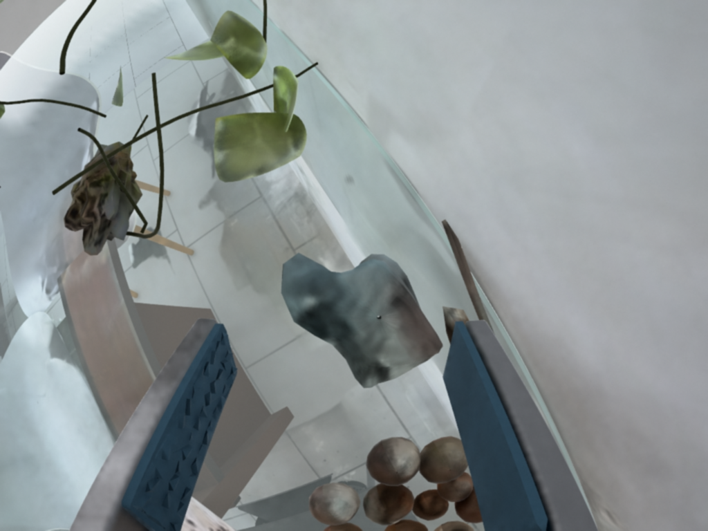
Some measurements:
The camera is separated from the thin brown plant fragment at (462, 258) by 5.2in.
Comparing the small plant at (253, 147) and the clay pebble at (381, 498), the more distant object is the small plant.
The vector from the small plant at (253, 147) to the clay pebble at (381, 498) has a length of 6.9in.
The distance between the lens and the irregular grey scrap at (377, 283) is 5.0in.
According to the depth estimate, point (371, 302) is 4.9in from the camera.
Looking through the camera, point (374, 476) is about 4.2in away.
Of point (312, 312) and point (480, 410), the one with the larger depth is point (312, 312).
